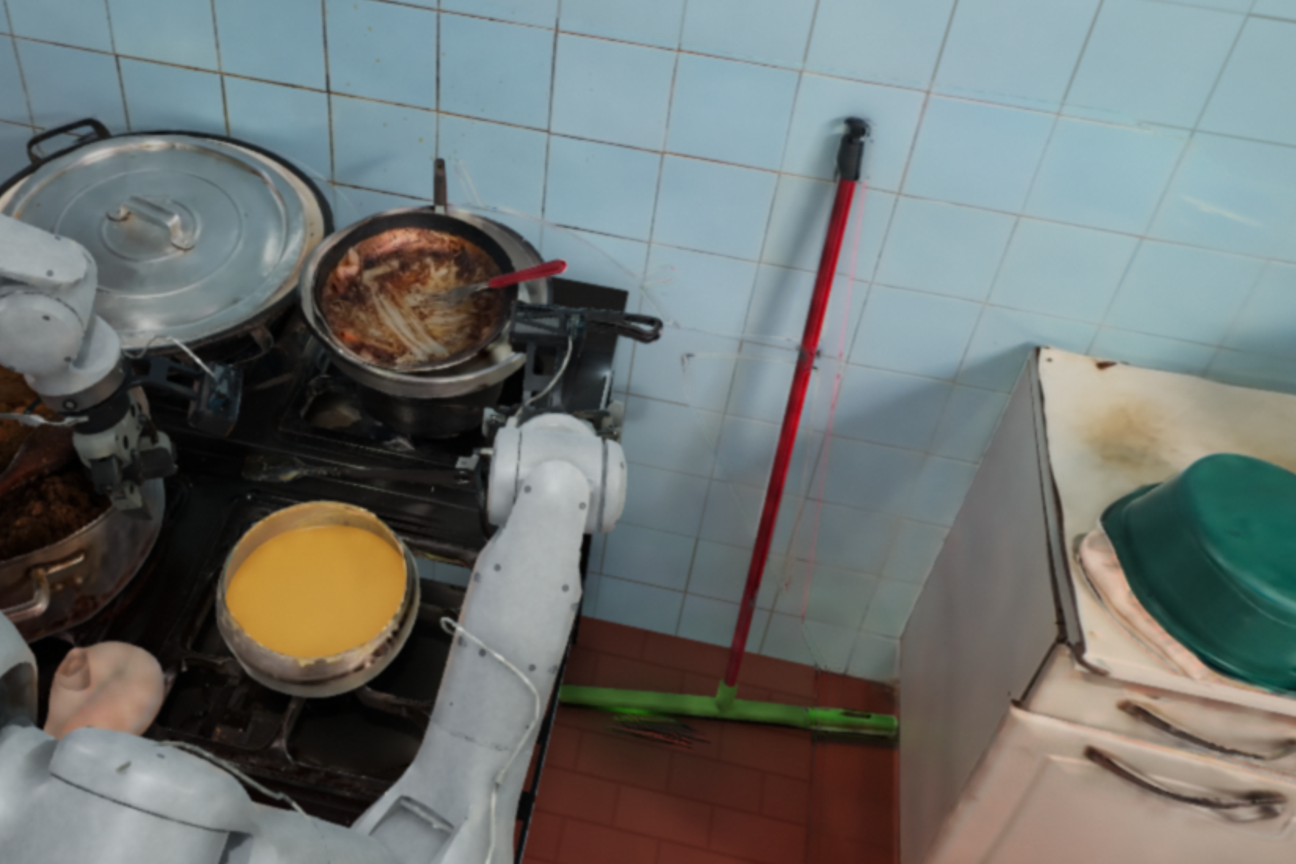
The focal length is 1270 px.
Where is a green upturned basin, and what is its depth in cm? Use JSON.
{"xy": [1279, 549], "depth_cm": 133.7}
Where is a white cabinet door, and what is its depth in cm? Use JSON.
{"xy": [1084, 808], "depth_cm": 154.1}
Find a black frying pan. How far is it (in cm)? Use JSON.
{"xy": [377, 318], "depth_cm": 149.3}
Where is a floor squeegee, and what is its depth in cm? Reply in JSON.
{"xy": [874, 728], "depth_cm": 213.3}
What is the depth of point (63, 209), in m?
1.625
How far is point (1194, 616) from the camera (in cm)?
132.8
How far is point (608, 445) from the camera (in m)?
0.987
